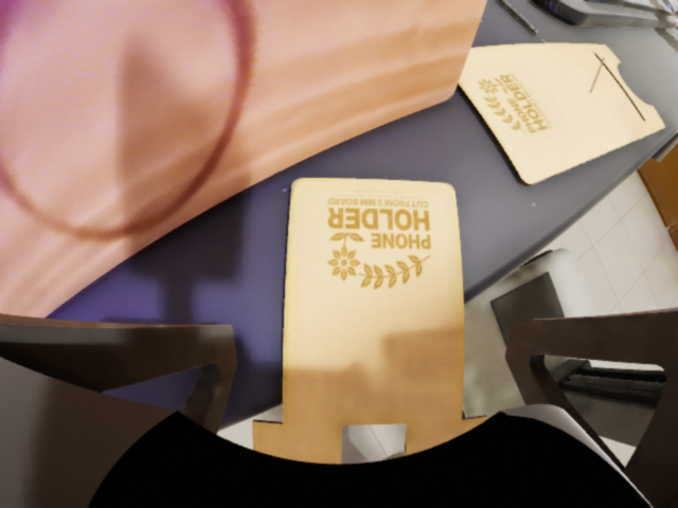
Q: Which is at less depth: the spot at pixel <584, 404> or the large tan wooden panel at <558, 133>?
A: It's the large tan wooden panel at <558, 133>.
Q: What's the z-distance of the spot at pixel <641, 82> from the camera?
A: 16.0 cm from the camera.
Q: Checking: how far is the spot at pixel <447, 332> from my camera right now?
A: 11.1 cm from the camera.
